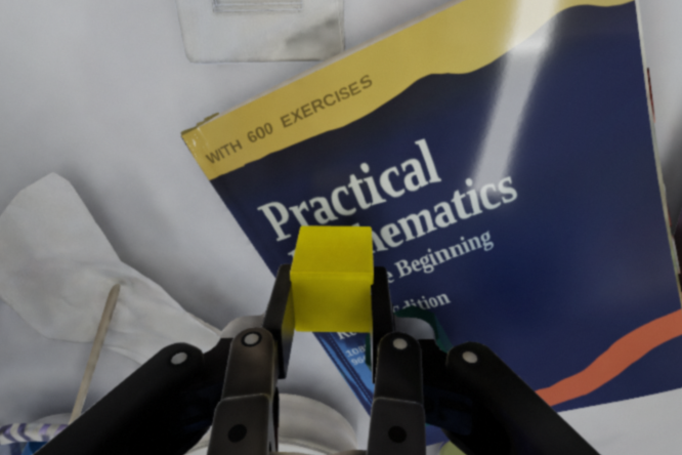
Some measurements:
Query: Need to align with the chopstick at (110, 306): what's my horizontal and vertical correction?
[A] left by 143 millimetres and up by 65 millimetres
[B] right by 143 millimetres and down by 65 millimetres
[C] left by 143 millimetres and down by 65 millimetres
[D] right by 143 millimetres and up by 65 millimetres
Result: C
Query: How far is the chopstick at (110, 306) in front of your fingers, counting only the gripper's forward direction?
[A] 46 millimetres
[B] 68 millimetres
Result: B
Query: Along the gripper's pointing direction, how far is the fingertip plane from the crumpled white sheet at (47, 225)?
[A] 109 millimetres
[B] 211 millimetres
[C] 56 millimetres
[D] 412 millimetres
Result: C
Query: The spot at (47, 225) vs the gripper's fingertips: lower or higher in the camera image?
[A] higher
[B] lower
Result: A
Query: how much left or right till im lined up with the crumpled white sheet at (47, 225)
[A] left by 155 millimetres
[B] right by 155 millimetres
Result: A
